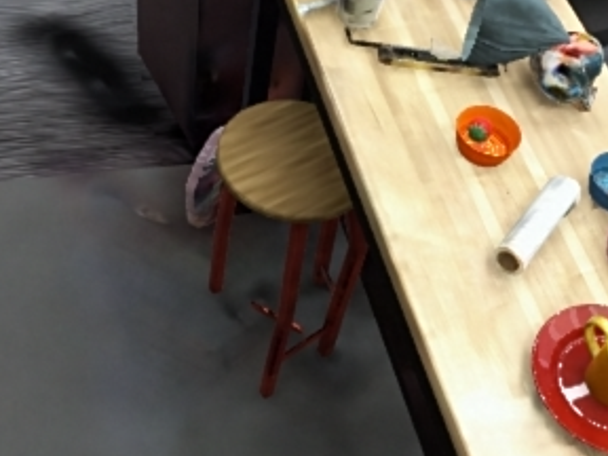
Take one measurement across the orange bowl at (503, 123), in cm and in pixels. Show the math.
Real span ~ 11.5 cm
Edges: (456, 136), (520, 136)
Span in pixels = 520 - 456 = 64 px
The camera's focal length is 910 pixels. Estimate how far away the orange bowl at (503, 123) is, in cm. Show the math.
Distance = focal length * real span / span in pixels = 910 * 11.5 / 64 = 163.5 cm
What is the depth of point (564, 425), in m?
1.31
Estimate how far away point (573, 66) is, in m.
1.68
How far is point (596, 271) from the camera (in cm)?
153.1
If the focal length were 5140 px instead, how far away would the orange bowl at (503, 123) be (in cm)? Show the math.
Distance = focal length * real span / span in pixels = 5140 * 11.5 / 64 = 923.6 cm
